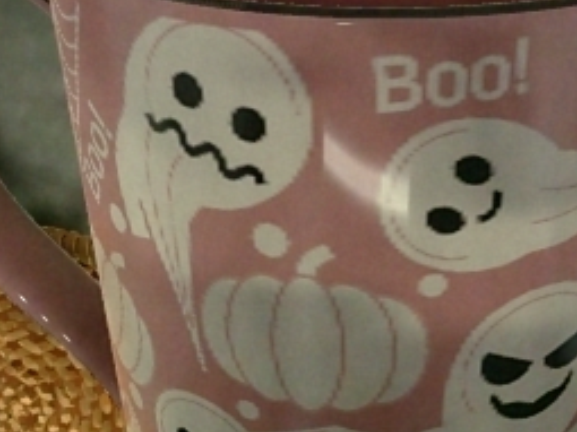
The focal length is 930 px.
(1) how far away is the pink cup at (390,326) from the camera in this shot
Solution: 103mm
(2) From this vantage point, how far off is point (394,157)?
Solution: 93mm
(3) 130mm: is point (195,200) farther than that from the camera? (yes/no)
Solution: No
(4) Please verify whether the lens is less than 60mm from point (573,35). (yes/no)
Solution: No
